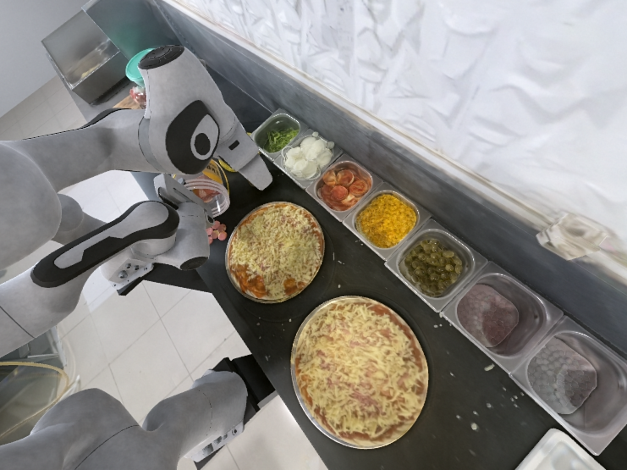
<question>Using depth, how far is the surface at 250,275 from the raw pizza at 380,389 (cm)? A rough figure will do. Say it as you would aloud.</question>
<answer>forty-nine centimetres</answer>
<question>How far back from the lens is the raw pizza at 380,389 (cm)? A rough figure will do. Say it as you would aloud.</question>
<answer>sixty centimetres</answer>
<question>Please tell me the depth of the surface at 572,445 as seen from the camera. Give it in cm. A rough figure will do. Say it as you would aloud.</question>
<answer>fifty centimetres</answer>
<question>Could you check if the surface at 423,215 is closer to the camera than 40 centimetres? (Y/N)</question>
<answer>N</answer>
